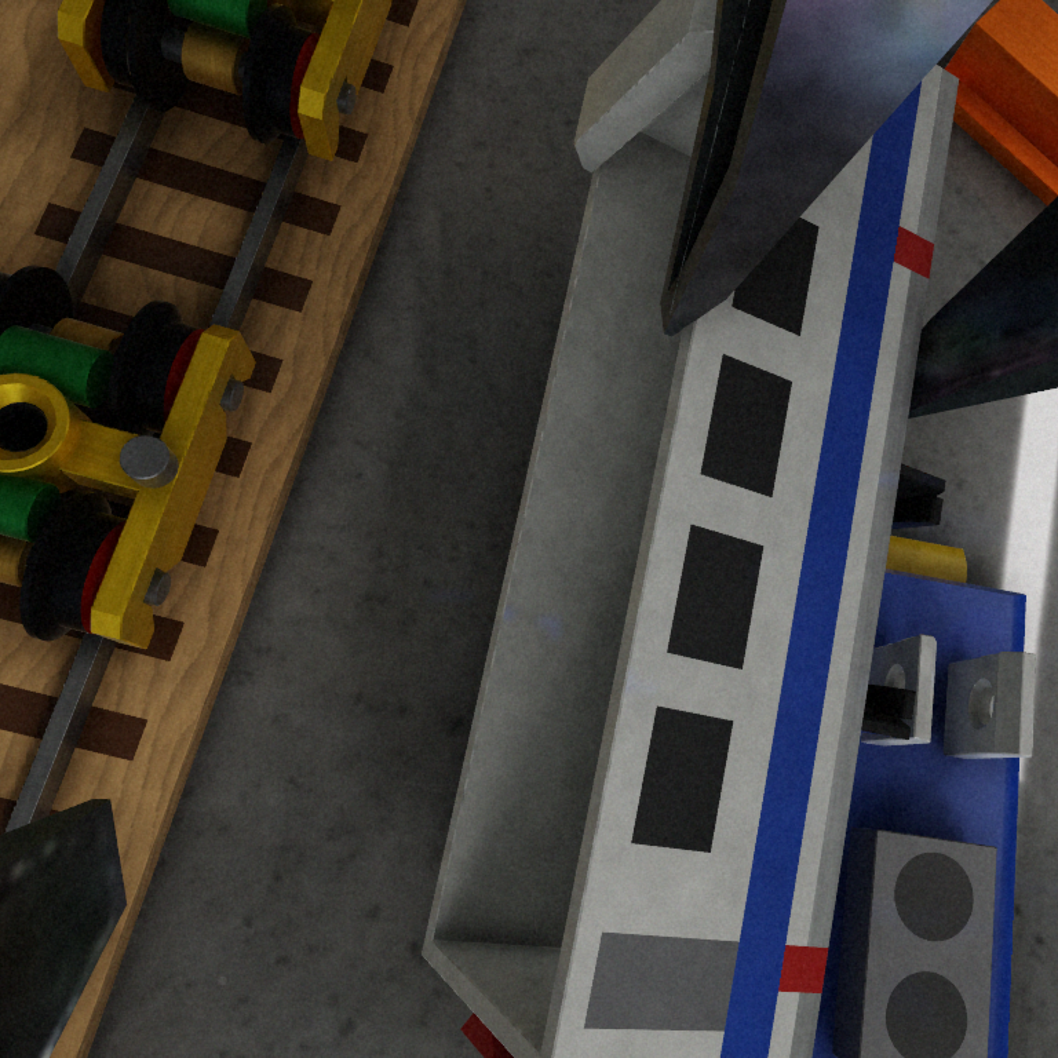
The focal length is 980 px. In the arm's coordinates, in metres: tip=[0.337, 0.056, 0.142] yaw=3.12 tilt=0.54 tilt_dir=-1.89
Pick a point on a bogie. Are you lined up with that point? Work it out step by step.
Bogie: pixel (192, 374)
Going straight down, the gripper lands at: (523, 816)
Offset right in the image ≈ -0.070 m
Offset up in the image ≈ 0.088 m
Image right, in the arm's axes = (cos(yaw), sin(yaw)) = (cos(3.12), sin(3.12)) = (-1.000, 0.022)
Image up, in the arm's axes = (-sin(yaw), cos(yaw)) = (-0.022, -1.000)
Move = offset right · image right + offset up · image up = -0.070 · (-1.000, 0.022) + 0.088 · (-0.022, -1.000) = (0.068, -0.090) m
New position = tip + move = (0.337, 0.056) + (0.068, -0.090) = (0.405, -0.034) m
Distance to move = √(0.068² + (-0.090)²) = 0.113 m
Lined up (within 0.02 m)? 0.113 ≥ 0.02, so no
